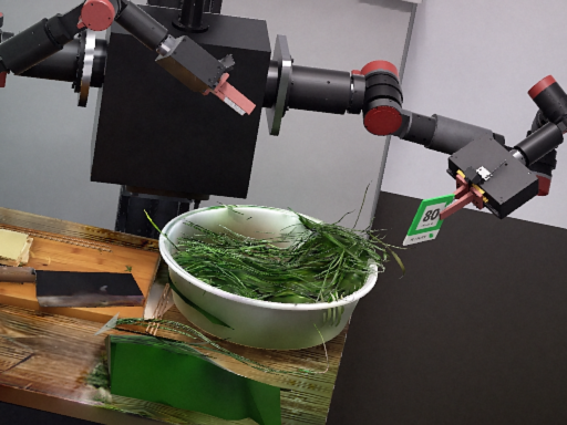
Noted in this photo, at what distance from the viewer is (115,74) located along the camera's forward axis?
4028 mm

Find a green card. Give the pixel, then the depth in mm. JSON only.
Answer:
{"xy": [428, 213], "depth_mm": 3813}

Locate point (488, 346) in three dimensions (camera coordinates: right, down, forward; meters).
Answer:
(0.500, 0.327, 5.436)

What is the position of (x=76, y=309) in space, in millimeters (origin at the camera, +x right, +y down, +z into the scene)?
(-347, 163, 3751)

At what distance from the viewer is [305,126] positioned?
17.891 feet

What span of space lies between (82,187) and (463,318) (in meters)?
1.007

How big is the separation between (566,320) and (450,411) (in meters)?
0.631

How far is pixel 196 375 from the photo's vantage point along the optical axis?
11.720ft

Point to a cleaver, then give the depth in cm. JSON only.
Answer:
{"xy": [86, 291], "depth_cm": 380.2}

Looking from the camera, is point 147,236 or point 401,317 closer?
point 147,236

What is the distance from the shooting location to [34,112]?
5.536 metres

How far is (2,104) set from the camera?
18.172 feet

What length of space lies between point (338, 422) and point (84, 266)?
1.261 m

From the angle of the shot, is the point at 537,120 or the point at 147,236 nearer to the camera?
the point at 537,120

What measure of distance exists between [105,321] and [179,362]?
0.230m

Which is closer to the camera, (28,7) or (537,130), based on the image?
(537,130)

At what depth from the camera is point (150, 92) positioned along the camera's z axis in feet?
13.281

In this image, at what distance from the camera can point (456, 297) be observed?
5.648 meters

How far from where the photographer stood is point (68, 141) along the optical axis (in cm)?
555.6

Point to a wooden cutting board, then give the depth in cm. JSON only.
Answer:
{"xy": [17, 291], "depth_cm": 377.0}
